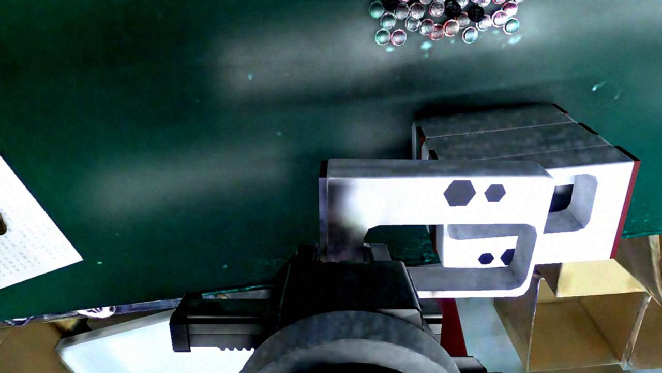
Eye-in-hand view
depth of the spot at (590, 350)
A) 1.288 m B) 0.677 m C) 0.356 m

A)

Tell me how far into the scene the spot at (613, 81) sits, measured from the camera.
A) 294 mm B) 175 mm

A)

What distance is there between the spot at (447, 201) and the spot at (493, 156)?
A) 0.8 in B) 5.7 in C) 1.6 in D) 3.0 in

D)

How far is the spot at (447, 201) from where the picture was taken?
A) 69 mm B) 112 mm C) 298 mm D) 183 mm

D)

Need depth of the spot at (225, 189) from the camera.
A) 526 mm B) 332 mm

B)

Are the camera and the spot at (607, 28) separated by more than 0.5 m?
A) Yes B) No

B)

